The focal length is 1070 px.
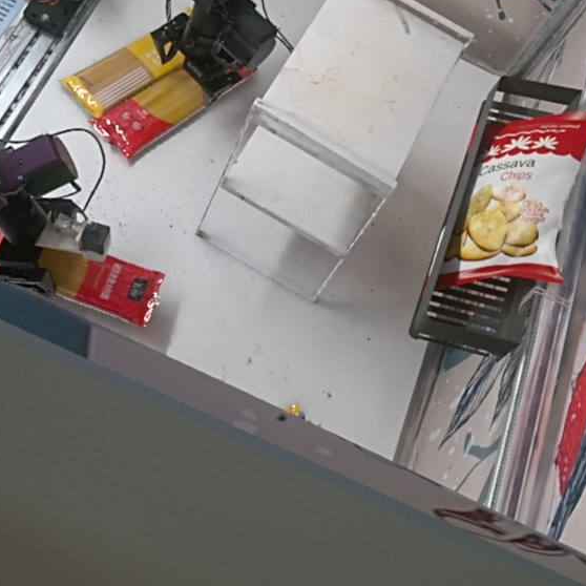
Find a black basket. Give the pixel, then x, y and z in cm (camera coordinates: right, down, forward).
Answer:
(521, 296), at (26.6, 0.3, 124.7)

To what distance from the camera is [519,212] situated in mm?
1243

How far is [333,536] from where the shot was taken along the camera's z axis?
53.9 cm

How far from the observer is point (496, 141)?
1355 mm

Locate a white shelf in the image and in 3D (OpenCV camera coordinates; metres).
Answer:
(383, 61), at (0.122, -0.310, 1.403)

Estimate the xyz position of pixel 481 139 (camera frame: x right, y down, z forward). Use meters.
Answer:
(0.247, -0.201, 1.380)

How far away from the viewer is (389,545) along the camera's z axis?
0.523m

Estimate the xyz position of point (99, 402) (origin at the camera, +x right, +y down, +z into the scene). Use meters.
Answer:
(-0.089, 0.049, 0.498)

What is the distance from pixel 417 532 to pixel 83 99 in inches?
49.18

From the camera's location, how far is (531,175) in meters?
1.264

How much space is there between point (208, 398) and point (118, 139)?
1147 mm

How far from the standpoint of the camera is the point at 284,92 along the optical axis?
1334 millimetres

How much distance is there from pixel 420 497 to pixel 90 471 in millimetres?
179

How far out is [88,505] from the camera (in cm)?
64.0

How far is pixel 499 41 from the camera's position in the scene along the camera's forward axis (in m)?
1.918
